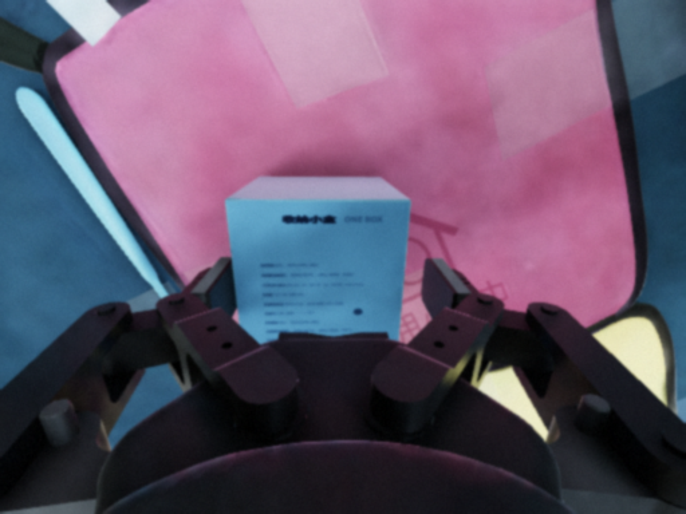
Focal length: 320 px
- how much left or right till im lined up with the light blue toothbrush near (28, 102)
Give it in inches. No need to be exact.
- 6 inches to the left or so.
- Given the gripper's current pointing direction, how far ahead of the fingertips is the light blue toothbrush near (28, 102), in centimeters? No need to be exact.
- The light blue toothbrush near (28, 102): 4 centimeters.
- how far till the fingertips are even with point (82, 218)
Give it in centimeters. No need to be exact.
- Looks like 5 centimeters.
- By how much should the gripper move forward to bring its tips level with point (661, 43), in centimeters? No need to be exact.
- Around 6 centimeters to go.
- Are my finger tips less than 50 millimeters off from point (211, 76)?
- Nope
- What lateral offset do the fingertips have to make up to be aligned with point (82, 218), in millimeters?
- That's 150 millimeters to the left.
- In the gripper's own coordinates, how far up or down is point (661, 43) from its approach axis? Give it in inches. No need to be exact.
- You'd move 4 inches up.
